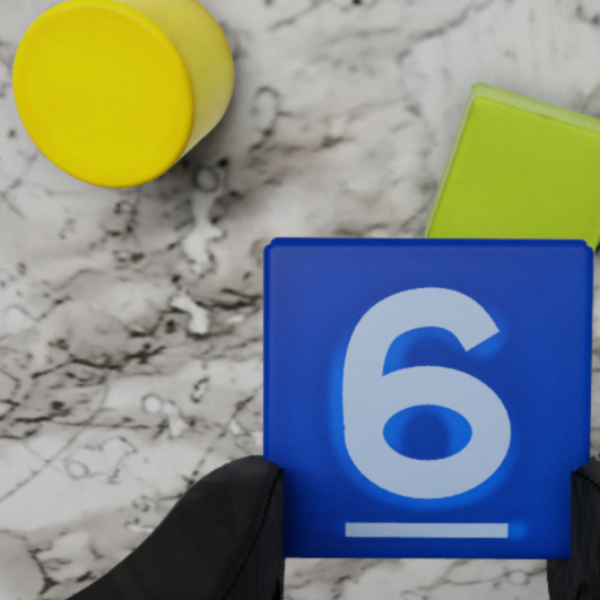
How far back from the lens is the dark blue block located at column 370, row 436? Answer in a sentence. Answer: The camera is 7.9cm from the dark blue block located at column 370, row 436.
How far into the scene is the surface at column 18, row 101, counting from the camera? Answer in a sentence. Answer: It's 15.0cm away.
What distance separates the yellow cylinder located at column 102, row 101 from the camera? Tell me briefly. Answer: Roughly 14.8cm from the viewpoint.
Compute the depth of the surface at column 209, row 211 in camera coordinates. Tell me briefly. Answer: 18.6cm, roughly.
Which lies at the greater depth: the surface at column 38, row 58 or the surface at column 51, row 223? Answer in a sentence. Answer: It's the surface at column 51, row 223.
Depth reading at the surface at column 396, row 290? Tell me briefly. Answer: Around 8.0cm.
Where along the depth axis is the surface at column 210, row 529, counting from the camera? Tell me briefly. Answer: Somewhere near 6.2cm.
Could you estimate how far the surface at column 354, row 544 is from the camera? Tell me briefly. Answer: About 7.9cm from the camera.
